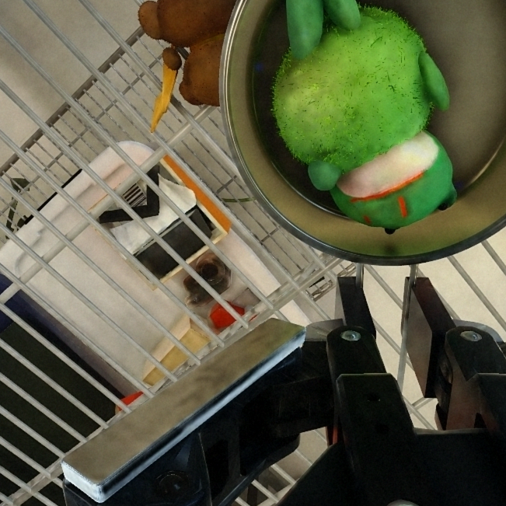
(1) Would the gripper still be short of the brown plush toy at pixel (183, 6) after advancing 13 cm in the direction it points?
Solution: No
(2) The brown plush toy at pixel (183, 6) — left of the gripper or not?
Solution: Yes
